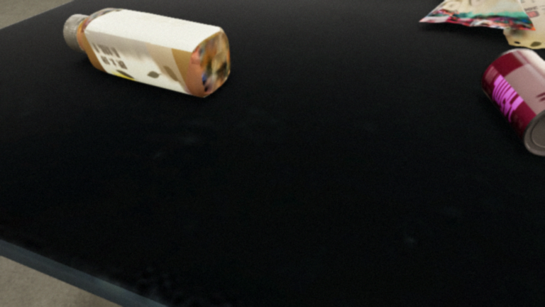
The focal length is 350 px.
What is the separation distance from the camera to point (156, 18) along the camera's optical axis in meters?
0.351

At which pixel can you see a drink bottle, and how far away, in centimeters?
(158,50), 32.4 centimeters

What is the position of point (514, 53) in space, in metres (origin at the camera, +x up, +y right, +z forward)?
(0.088, 0.214, 0.313)

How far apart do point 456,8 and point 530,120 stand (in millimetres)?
274

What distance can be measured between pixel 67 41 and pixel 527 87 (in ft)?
1.458

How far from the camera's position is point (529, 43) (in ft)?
1.442

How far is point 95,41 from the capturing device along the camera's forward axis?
352mm

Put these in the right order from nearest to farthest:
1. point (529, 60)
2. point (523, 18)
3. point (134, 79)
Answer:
point (529, 60), point (134, 79), point (523, 18)

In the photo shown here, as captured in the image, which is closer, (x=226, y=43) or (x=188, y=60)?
(x=188, y=60)

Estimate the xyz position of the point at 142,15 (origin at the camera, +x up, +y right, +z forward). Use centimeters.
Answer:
(13.9, -13.1, 35.7)

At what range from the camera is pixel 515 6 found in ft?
1.503

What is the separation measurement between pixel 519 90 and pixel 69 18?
0.439 metres

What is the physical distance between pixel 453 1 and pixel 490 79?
221mm

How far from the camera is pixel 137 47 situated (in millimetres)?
333

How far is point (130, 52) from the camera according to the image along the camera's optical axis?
33.9cm

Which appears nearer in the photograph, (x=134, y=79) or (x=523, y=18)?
(x=134, y=79)

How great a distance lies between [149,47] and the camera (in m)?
0.327

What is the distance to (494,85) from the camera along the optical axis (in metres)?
0.314
